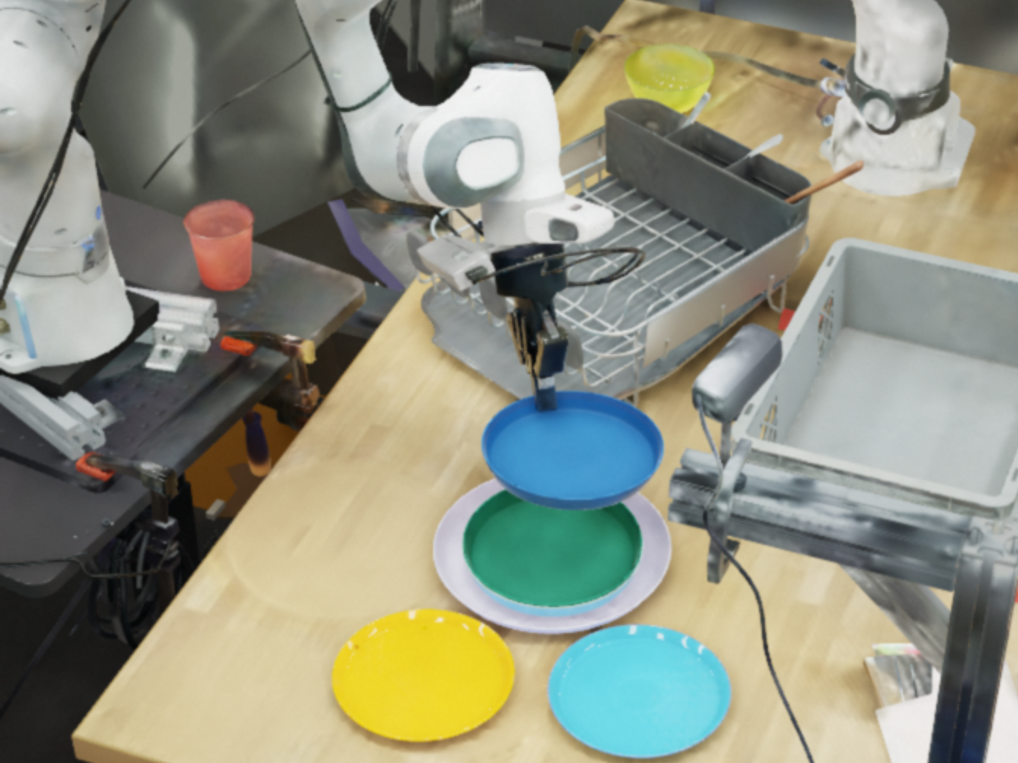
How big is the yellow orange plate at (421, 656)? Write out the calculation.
True span ≈ 17.8 cm
Opposite edges: (332, 675), (514, 675)
Span in the image = 514 - 332 = 182 px
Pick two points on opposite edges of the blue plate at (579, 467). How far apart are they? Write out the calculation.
True span ≈ 18.3 cm
Opposite edges: (481, 450), (663, 450)
Span in the image = 663 - 481 = 182 px
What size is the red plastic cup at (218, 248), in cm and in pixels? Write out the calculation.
True span ≈ 10.5 cm
Opposite edges: (218, 200), (218, 290)
Span in the image = 290 - 200 = 90 px
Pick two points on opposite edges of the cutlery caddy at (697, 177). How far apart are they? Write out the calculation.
True span ≈ 10.5 cm
Opposite edges: (680, 211), (720, 133)
Span in the image = √((720 - 680)² + (211 - 133)²) = 88 px
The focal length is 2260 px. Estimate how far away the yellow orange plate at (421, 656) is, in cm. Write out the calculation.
Distance from the camera = focal length · true span / span in the image = 2260 · 17.8 / 182 = 221.0 cm
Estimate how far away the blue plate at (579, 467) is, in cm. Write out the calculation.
Distance from the camera = focal length · true span / span in the image = 2260 · 18.3 / 182 = 227.2 cm
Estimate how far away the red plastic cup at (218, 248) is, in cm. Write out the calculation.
Distance from the camera = focal length · true span / span in the image = 2260 · 10.5 / 90 = 263.7 cm
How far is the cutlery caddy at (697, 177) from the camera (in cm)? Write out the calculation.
Distance from the camera = focal length · true span / span in the image = 2260 · 10.5 / 88 = 269.7 cm
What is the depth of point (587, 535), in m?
2.346
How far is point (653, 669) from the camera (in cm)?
221.0
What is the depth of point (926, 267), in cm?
255.1
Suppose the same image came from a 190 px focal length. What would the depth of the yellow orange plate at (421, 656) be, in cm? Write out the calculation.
Distance from the camera = focal length · true span / span in the image = 190 · 17.8 / 182 = 18.6 cm
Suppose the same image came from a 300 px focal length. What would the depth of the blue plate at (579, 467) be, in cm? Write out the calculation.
Distance from the camera = focal length · true span / span in the image = 300 · 18.3 / 182 = 30.2 cm
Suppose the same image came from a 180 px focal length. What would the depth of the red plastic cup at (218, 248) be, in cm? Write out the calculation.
Distance from the camera = focal length · true span / span in the image = 180 · 10.5 / 90 = 21.0 cm
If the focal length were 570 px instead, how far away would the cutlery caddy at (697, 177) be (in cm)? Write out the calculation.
Distance from the camera = focal length · true span / span in the image = 570 · 10.5 / 88 = 68.0 cm
